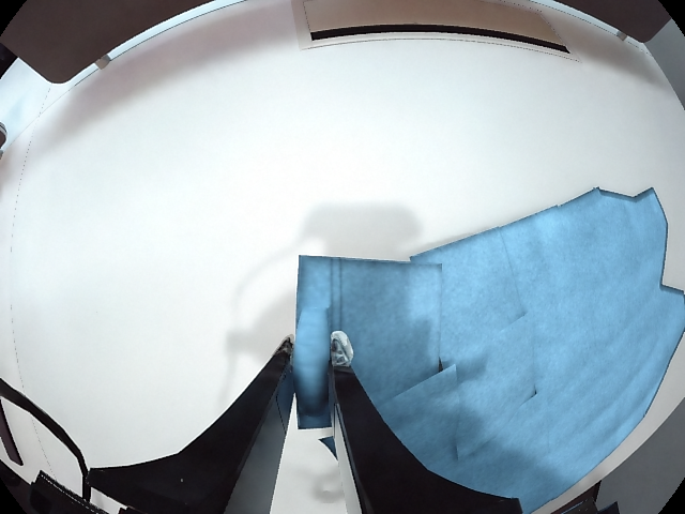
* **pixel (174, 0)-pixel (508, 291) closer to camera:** Pixel (508, 291).
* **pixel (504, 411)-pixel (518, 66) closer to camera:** Pixel (504, 411).
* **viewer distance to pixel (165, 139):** 22 centimeters.
